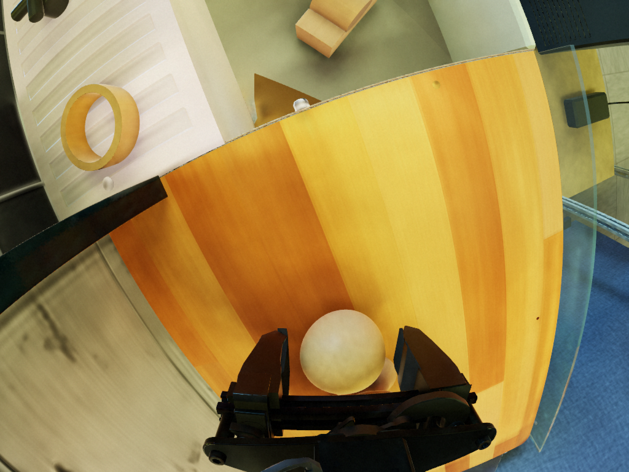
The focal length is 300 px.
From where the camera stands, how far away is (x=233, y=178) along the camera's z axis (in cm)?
12.9

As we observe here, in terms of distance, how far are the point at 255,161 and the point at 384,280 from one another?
8.5 cm

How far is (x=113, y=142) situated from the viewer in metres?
0.11

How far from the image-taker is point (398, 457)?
68 millimetres

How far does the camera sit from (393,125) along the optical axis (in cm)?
12.2

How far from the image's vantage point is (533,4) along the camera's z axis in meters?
0.33

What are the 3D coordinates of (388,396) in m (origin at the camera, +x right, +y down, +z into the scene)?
(0.028, 0.061, 0.101)

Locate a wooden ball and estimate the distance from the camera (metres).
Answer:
(328,359), 0.120 metres

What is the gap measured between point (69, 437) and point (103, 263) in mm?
87

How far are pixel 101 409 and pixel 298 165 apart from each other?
139 mm

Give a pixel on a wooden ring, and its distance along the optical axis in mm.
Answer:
[85,100], 104 mm

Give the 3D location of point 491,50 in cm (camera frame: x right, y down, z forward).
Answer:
(10.8, -11.3, 13.8)

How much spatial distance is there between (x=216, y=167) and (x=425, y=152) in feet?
0.31

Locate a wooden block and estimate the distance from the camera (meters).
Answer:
(328,42), 0.161 meters

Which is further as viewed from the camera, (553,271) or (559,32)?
(559,32)

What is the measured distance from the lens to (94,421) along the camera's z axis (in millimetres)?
84

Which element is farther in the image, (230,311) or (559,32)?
(559,32)

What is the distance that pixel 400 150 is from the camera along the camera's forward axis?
126 millimetres

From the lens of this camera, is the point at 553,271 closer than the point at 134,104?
No

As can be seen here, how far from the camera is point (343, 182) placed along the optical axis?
0.13m
